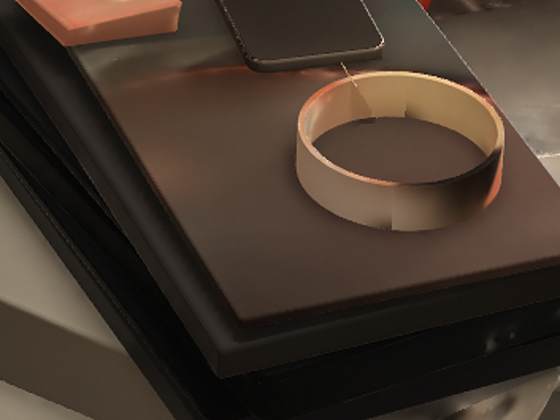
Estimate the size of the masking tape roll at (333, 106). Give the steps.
Actual span ≈ 9.8 cm
Edge pixels: (296, 151), (502, 151)
Apparent span = 502 − 296 = 206 px
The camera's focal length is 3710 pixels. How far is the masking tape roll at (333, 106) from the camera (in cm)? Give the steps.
Depth = focal length × actual span / apparent span = 3710 × 9.8 / 206 = 176.5 cm
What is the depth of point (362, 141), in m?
1.81
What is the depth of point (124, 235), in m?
1.82
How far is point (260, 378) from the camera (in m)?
1.72
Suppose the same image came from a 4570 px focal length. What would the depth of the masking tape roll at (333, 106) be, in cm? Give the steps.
Depth = focal length × actual span / apparent span = 4570 × 9.8 / 206 = 217.4 cm
